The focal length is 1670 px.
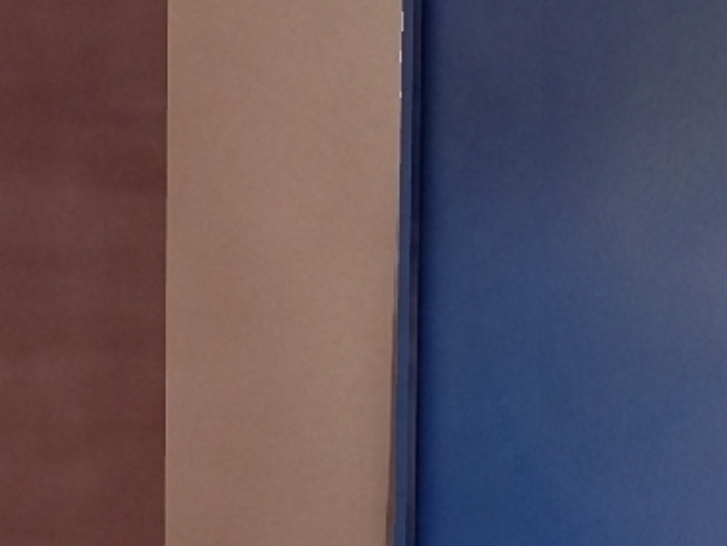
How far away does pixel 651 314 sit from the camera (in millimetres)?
161

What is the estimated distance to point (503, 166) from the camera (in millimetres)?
164

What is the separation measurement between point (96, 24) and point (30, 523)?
18.0 centimetres

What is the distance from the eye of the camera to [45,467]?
0.595m

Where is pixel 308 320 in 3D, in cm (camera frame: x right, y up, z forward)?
(-0.5, -0.5, 16.6)

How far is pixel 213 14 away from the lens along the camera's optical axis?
168 millimetres

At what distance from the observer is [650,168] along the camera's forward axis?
0.162m

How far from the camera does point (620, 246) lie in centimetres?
16.1

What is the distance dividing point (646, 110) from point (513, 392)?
3.0cm

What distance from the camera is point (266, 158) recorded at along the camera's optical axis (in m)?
0.167

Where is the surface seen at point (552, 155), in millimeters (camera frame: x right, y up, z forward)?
(18, 11, 163)

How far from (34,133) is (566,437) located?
0.462m

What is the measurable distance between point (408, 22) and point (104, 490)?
1.474 feet

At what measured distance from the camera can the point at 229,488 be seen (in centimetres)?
16.7

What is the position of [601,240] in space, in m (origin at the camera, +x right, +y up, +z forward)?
(0.023, 0.003, 0.162)

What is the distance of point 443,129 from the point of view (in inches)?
6.48

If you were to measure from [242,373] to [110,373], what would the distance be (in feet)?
1.424

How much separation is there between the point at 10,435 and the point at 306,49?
1.489 ft
